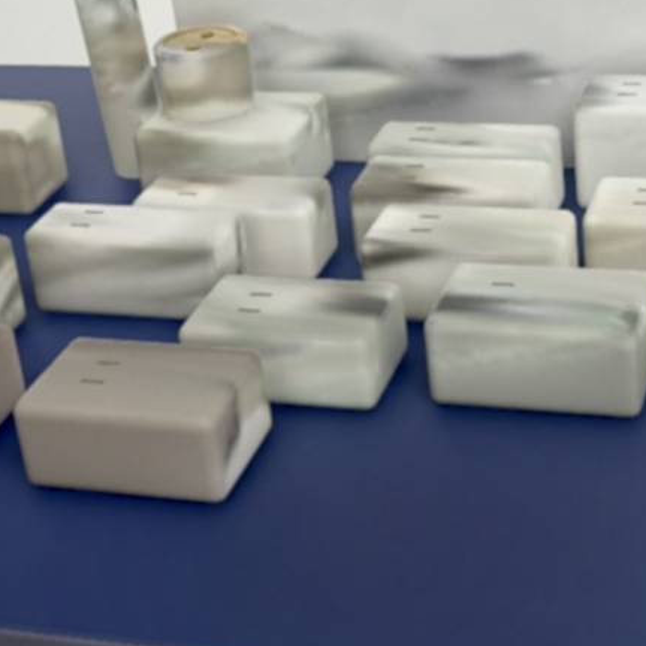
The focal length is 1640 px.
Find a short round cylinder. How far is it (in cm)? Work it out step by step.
Location: (211, 78)
Edge pixels: (157, 80), (251, 67)
Apparent size = sqrt((251 - 157)^2 + (80 - 67)^2) = 95 px
Physical size ≈ 3.6 cm
Distance = focal length * physical size / apparent size = 1640 * 3.6 / 95 = 62.1 cm
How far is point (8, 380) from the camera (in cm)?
49.2
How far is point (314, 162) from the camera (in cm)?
62.6
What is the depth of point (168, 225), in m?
0.540
